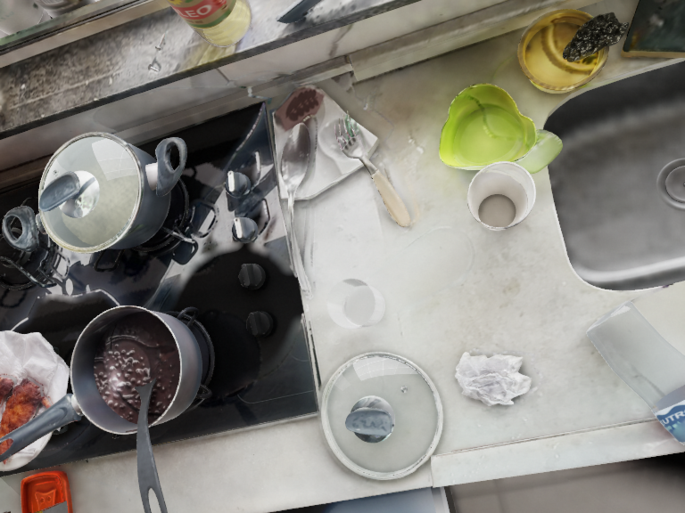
Question: What's the 3D distance the green plastic container located at (480, 123) to the stove dial located at (241, 182) (inches)? Format: JSON
Answer: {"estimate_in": 14.3}

Question: When you look at this photo, can you tell me which of the two, the dark grey serving spoon located at (145, 479) or the white cup located at (509, 203), is positioned farther away from the camera that took it? Format: JSON
Answer: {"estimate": "white cup"}

Question: Range to the grey bean pot located at (169, 342) (inches)? Format: JSON
Answer: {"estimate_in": 29.6}

Question: From the camera, how far is the stove dial located at (241, 182) (inches)? Format: JSON
Answer: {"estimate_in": 33.1}

